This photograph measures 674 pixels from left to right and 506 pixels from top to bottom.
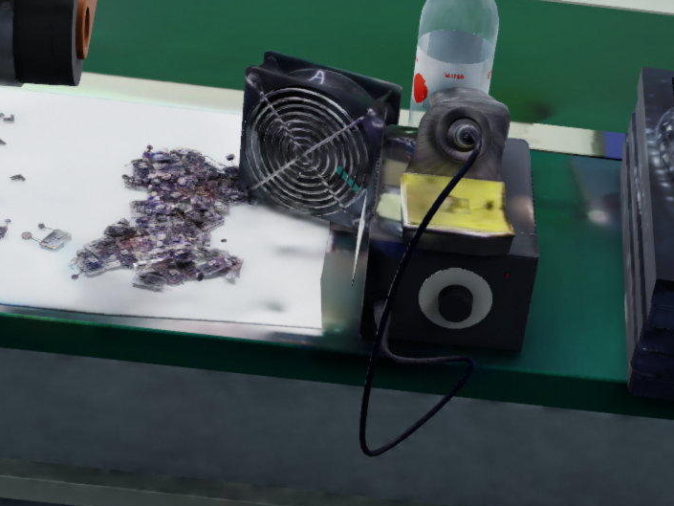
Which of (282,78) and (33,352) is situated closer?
(282,78)

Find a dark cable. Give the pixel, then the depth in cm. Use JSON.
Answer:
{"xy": [379, 308], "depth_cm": 101.6}

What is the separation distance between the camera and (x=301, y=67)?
3.799 ft

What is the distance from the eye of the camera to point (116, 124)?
1.283 metres

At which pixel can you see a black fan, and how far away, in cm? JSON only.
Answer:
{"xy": [317, 138], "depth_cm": 114.7}

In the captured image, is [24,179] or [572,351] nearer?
[572,351]

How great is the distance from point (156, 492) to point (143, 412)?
1.358ft

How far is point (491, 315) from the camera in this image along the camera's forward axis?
102.9cm

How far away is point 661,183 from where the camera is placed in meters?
1.064

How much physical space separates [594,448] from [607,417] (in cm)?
7.6

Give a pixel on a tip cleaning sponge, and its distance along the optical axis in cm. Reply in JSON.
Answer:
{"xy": [483, 208], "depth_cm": 101.2}

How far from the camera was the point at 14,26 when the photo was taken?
26.39 inches

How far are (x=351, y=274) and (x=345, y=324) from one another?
67 millimetres

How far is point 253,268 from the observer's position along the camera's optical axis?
1114mm

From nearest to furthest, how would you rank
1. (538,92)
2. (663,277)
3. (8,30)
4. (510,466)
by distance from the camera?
1. (8,30)
2. (663,277)
3. (538,92)
4. (510,466)

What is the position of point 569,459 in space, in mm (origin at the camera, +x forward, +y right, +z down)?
(1999, 331, 294)

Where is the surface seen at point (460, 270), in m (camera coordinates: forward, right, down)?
(1.008, 0.088, 0.012)

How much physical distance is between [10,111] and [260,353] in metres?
0.396

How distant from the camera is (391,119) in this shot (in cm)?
114.6

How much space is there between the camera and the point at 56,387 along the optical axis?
2049 mm
